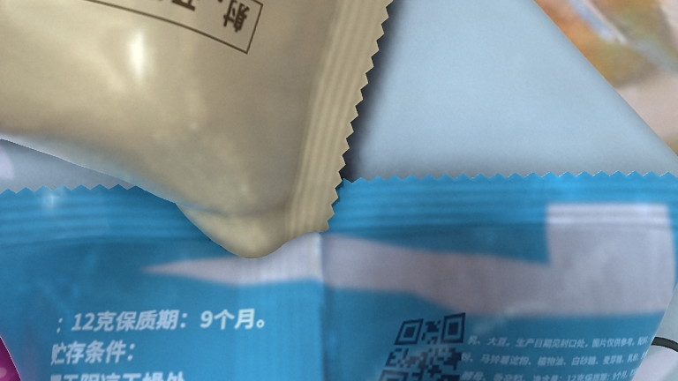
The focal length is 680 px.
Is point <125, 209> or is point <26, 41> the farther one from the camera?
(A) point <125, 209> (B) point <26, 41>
A
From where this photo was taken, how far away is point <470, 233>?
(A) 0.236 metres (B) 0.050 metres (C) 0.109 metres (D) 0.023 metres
C
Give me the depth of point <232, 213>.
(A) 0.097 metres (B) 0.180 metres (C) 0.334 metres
A
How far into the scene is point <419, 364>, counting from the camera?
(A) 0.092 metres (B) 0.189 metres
A
